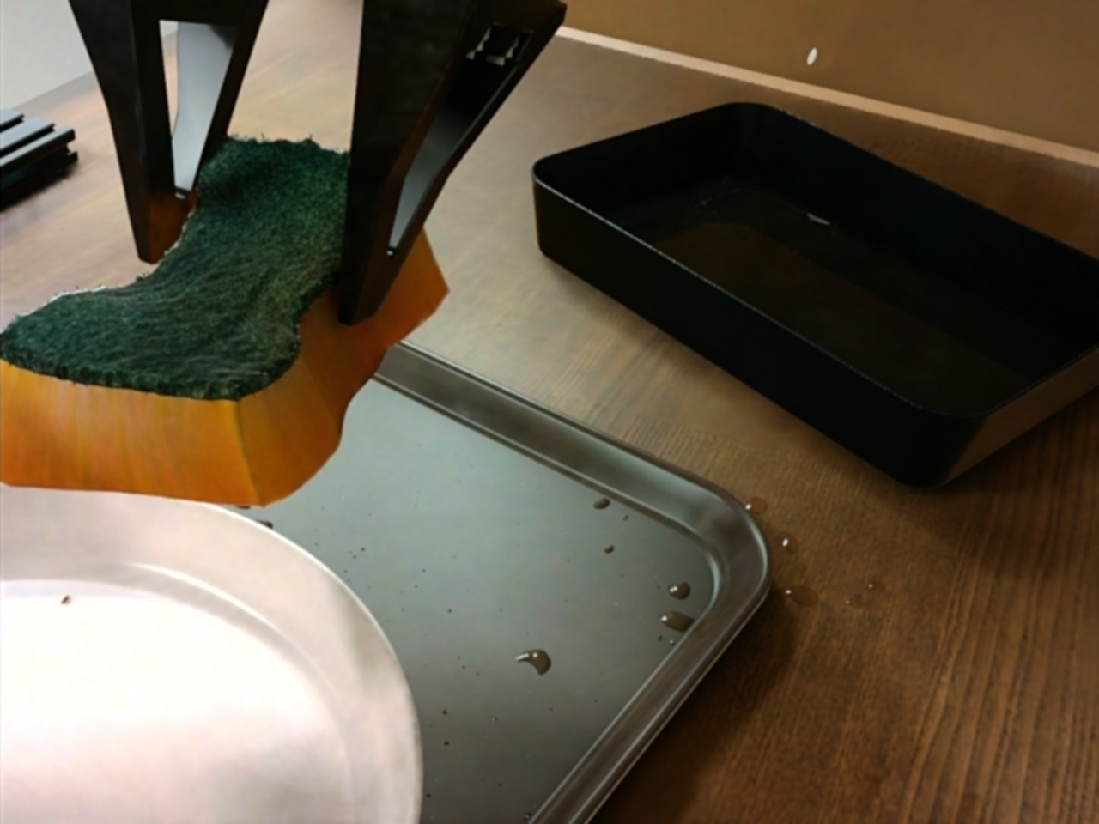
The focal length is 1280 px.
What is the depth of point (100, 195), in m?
0.67
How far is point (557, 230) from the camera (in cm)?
63.4
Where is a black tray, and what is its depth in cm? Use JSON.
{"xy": [836, 233], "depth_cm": 69.8}
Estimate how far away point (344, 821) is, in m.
0.27
